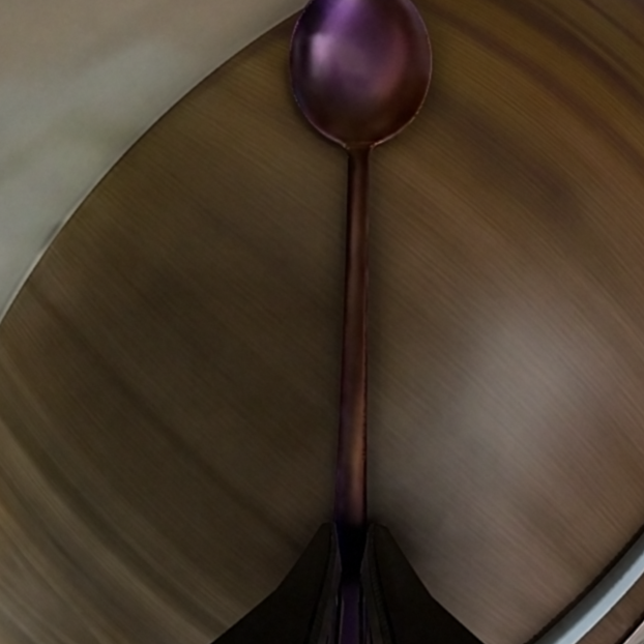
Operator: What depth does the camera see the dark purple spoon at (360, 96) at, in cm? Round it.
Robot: approx. 10 cm
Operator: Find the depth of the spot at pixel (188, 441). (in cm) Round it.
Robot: approx. 10 cm
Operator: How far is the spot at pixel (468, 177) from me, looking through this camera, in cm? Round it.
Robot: approx. 10 cm
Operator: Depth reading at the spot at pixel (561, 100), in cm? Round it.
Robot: approx. 10 cm
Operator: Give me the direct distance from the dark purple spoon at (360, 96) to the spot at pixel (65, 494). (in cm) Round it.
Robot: approx. 14 cm
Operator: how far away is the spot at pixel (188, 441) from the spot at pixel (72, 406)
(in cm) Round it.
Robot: approx. 4 cm
